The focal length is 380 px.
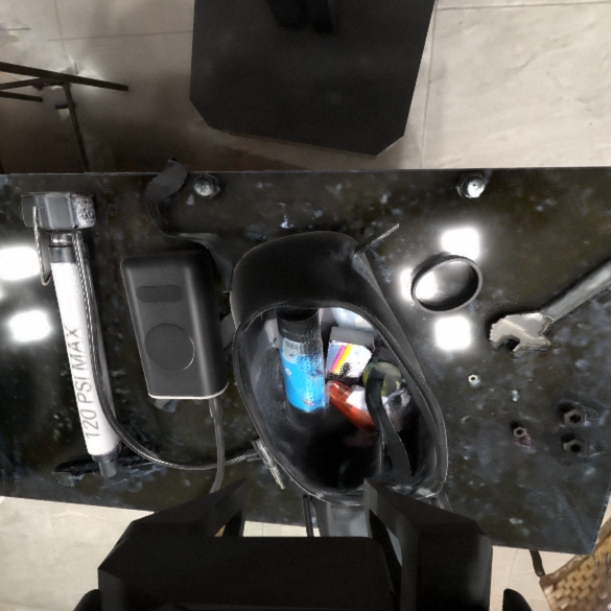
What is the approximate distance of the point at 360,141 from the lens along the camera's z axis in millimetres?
1044

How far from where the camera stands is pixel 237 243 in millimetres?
353

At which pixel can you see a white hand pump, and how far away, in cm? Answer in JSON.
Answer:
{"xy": [51, 208], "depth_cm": 32.6}

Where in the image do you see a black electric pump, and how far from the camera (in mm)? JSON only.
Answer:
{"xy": [164, 319], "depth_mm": 338}

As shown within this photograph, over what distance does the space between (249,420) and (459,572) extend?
333 millimetres

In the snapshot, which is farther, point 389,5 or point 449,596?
point 389,5

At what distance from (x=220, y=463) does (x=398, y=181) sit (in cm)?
33.3

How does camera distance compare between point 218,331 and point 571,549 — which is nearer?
point 218,331

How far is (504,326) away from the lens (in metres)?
0.332

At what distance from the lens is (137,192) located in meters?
0.351

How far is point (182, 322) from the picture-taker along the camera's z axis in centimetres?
33.7

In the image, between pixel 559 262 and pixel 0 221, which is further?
pixel 0 221

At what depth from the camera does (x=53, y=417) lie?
0.447m

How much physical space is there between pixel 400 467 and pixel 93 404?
303 millimetres

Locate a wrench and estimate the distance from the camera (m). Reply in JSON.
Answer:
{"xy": [521, 329], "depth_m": 0.331}

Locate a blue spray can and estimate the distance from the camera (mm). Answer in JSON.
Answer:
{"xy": [294, 332], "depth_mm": 277}

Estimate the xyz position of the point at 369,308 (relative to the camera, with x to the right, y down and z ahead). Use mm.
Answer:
(43, 2, 254)

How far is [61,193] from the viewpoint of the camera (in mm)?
319

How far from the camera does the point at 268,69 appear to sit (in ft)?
3.354

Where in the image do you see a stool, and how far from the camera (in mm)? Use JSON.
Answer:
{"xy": [0, 67], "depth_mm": 889}

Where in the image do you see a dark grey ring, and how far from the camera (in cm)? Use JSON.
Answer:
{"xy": [453, 305], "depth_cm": 33.4}

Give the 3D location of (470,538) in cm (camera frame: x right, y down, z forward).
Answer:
(4.4, 6.2, 10.0)

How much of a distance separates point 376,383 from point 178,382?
0.185 metres
